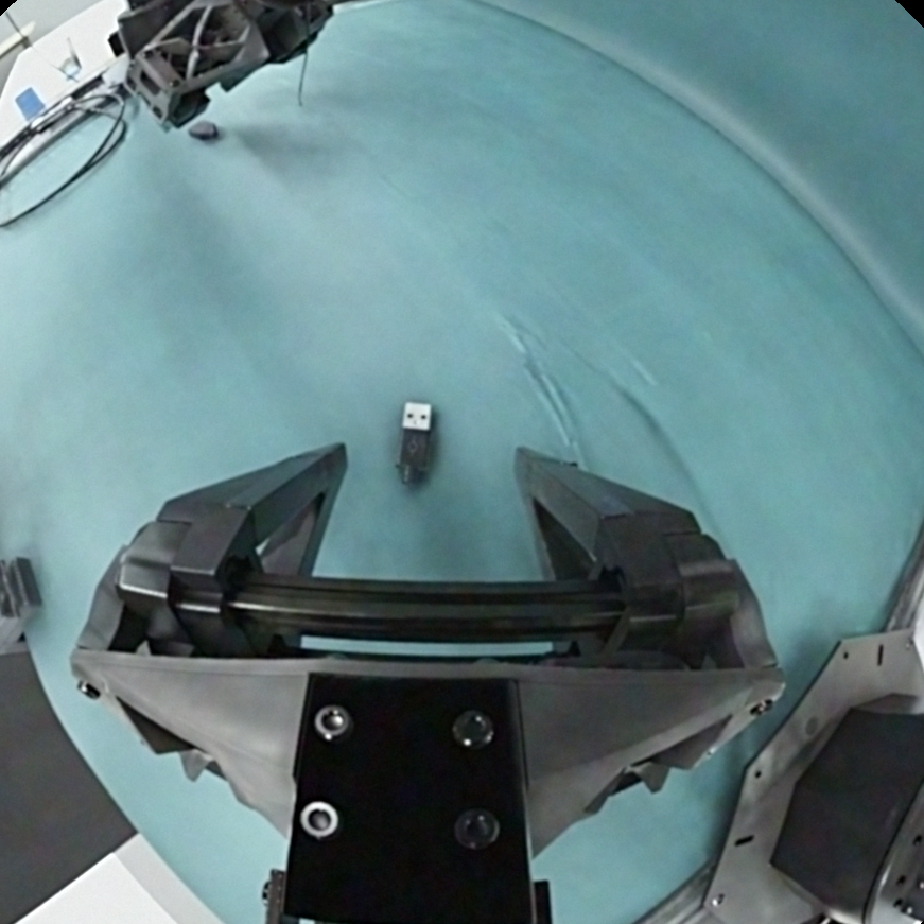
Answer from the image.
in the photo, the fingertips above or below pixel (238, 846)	above
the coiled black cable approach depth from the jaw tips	23.4 centimeters
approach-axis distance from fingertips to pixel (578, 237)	14.7 centimeters
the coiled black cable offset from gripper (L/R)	left 33.2 centimeters
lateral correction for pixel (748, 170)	right
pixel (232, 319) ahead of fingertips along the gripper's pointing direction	9.1 centimeters
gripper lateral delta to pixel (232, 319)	left 11.2 centimeters
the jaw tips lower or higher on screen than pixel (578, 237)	lower
